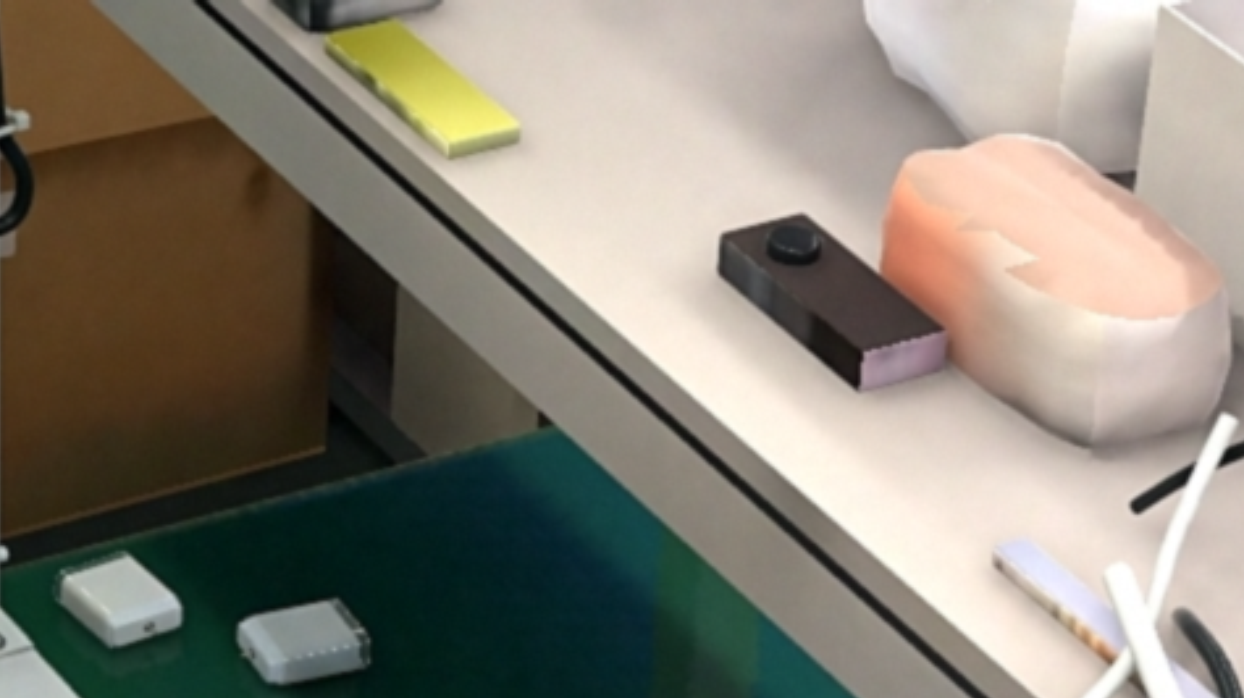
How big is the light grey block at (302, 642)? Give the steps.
Physical size: about 5.9 cm
Endpoints: (242, 654), (364, 630)
Size in the image = sqrt((364 - 242)^2 + (654 - 630)^2) = 124 px
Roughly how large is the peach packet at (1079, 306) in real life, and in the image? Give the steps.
Physical size: about 15.1 cm
Endpoints: (897, 179), (1217, 402)
Size in the image = sqrt((1217 - 897)^2 + (402 - 179)^2) = 390 px
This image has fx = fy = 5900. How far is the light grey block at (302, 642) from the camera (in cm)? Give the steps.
Depth = focal length * physical size / size in the image = 5900 * 5.9 / 124 = 280.7 cm
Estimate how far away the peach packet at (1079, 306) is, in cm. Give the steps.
Depth = focal length * physical size / size in the image = 5900 * 15.1 / 390 = 228.4 cm
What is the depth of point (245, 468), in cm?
435.0
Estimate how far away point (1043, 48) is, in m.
2.324
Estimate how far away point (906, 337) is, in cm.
222.7
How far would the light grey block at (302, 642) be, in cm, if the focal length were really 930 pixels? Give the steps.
Depth = focal length * physical size / size in the image = 930 * 5.9 / 124 = 44.2 cm
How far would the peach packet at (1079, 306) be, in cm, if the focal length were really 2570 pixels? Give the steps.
Depth = focal length * physical size / size in the image = 2570 * 15.1 / 390 = 99.5 cm
